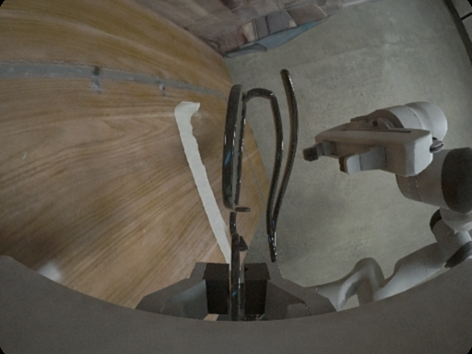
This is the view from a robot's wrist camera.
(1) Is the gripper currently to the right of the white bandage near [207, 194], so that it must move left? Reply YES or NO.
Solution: YES
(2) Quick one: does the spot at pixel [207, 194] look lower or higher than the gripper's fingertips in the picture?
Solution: higher
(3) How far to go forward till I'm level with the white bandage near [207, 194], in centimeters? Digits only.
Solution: 34.3
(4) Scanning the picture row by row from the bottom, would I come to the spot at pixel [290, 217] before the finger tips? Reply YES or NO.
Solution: NO
